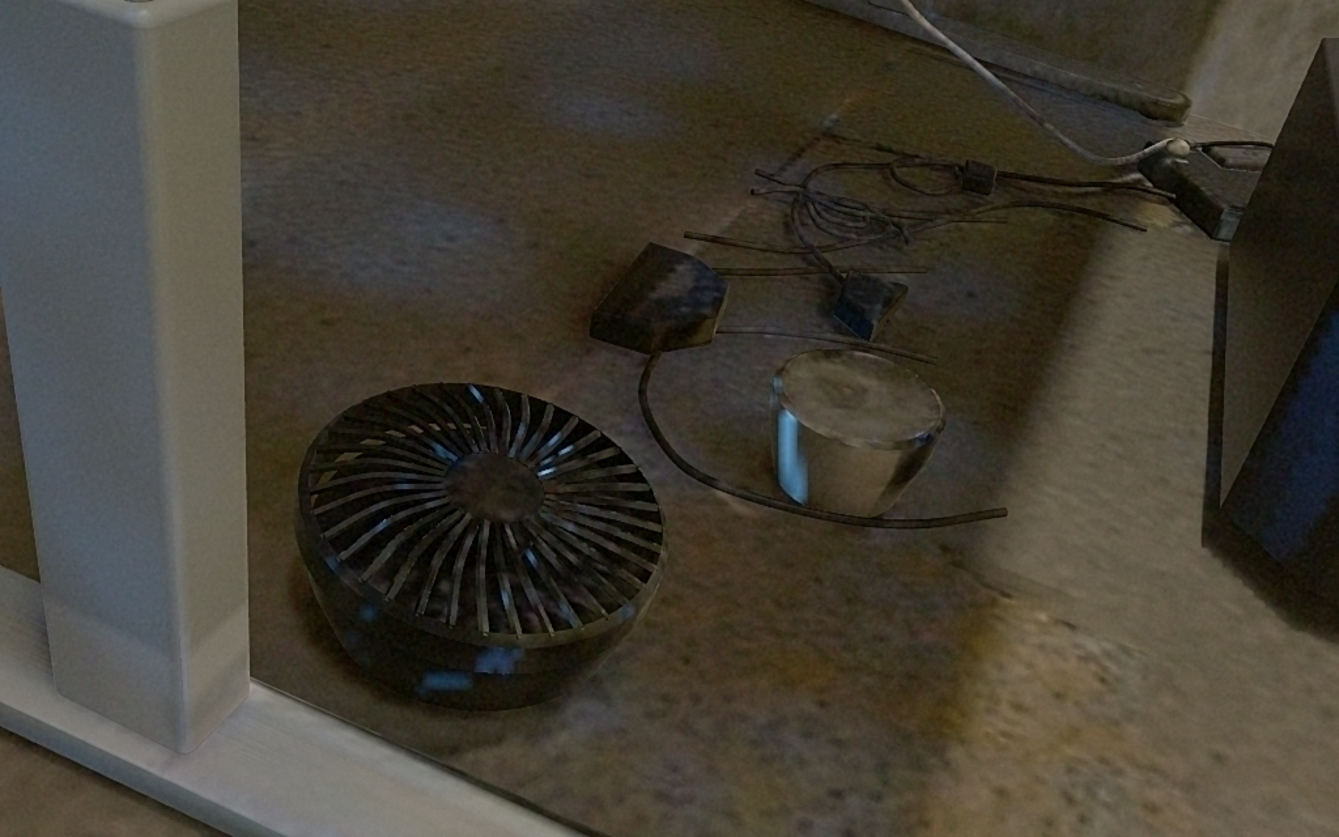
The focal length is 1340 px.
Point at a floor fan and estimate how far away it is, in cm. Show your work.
Location: (441, 538)
Edges: (296, 485), (647, 608)
Size in the image = √((647 − 296)² + (608 − 485)²) = 372 px
Actual size ≈ 19.6 cm
Depth = focal length × actual size / size in the image = 1340 × 19.6 / 372 = 70.6 cm
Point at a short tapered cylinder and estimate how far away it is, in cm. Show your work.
Location: (861, 438)
Edges: (768, 418), (935, 446)
Size in the image = √((935 − 768)² + (446 − 418)²) = 169 px
Actual size ≈ 11.2 cm
Depth = focal length × actual size / size in the image = 1340 × 11.2 / 169 = 88.8 cm
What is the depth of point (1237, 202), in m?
1.401
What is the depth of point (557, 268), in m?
1.129
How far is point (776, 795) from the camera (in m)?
0.707
